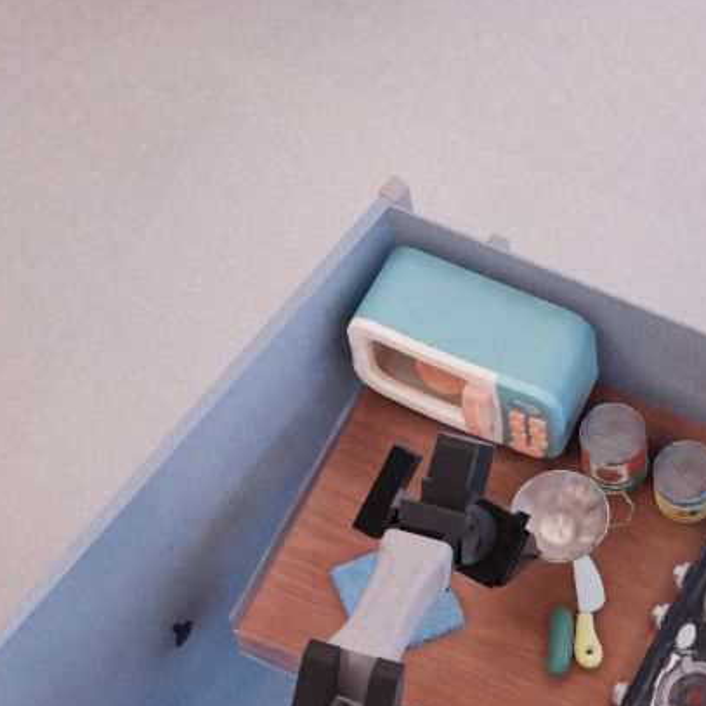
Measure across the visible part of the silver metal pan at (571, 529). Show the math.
Physical span ≈ 9.2 cm
Edges: (539, 475), (596, 547)
Span in the image = √((596 − 539)² + (547 − 475)²) = 92 px
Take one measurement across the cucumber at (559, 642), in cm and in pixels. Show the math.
Physical span ≈ 7.1 cm
Edges: (557, 676), (563, 607)
Span in the image = √((563 − 557)² + (676 − 607)²) = 69 px
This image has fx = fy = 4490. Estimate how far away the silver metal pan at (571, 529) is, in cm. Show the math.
Depth = focal length × physical span / span in the image = 4490 × 9.2 / 92 = 449.0 cm
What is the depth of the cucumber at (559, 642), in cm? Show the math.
Depth = focal length × physical span / span in the image = 4490 × 7.1 / 69 = 462.0 cm
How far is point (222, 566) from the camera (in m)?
4.650
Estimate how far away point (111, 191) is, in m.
5.520
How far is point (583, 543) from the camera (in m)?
4.410
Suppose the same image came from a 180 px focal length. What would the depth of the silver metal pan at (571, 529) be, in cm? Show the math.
Depth = focal length × physical span / span in the image = 180 × 9.2 / 92 = 18.0 cm
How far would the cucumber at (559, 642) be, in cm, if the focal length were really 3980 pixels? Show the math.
Depth = focal length × physical span / span in the image = 3980 × 7.1 / 69 = 409.5 cm
